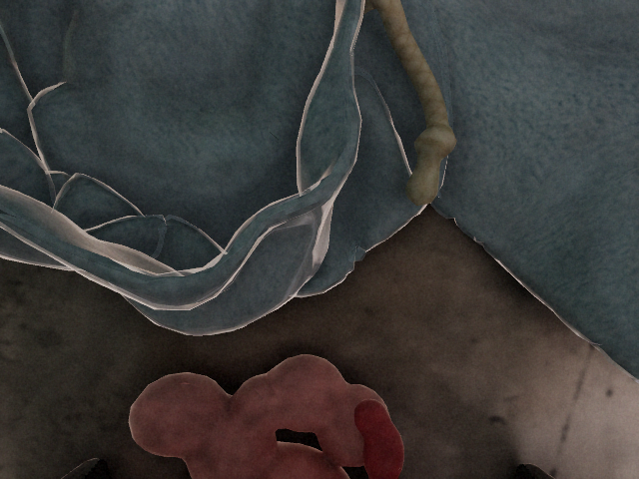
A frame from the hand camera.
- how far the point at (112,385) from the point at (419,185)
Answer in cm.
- about 8.1 cm
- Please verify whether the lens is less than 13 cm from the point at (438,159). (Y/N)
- Y
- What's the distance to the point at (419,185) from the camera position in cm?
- about 7.2 cm
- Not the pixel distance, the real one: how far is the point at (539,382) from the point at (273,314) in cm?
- about 6.4 cm
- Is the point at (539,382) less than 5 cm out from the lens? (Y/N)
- N
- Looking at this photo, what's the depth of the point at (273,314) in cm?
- about 9.2 cm
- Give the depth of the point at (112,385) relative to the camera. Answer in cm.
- about 9.3 cm
